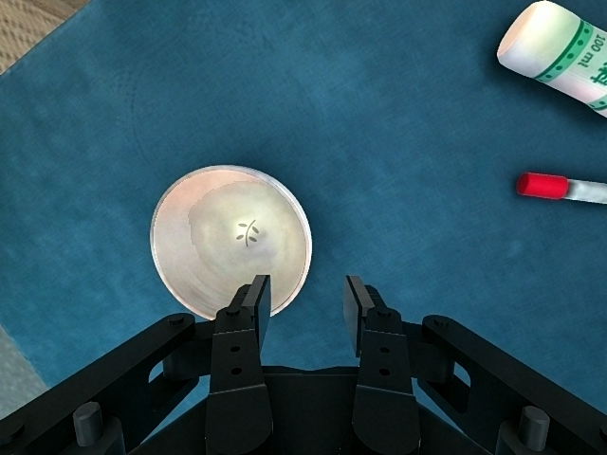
Does the surface at column 167, row 6 lie beyond 510 millimeters of the camera? Write 1 for yes and 0 for no.
=> 0
Which is closer to where the photo was taken from, the surface at column 53, row 441 or the surface at column 156, row 129?
=> the surface at column 53, row 441
Is it the cream bowl at column 206, row 222 or the surface at column 558, row 397 that's farther from the camera?
=> the cream bowl at column 206, row 222
How far away from the viewer does the surface at column 43, row 137 sit?
=> 275 millimeters
Check if the surface at column 321, row 336 is closer to camera than the surface at column 246, row 30. Write 1 for yes and 0 for no.
=> 0
Straight-line distance, the cream bowl at column 206, row 222 to the surface at column 558, row 397?
=> 239 millimeters
How far is the surface at column 167, row 6 to the surface at column 246, row 30?
=> 65 millimeters
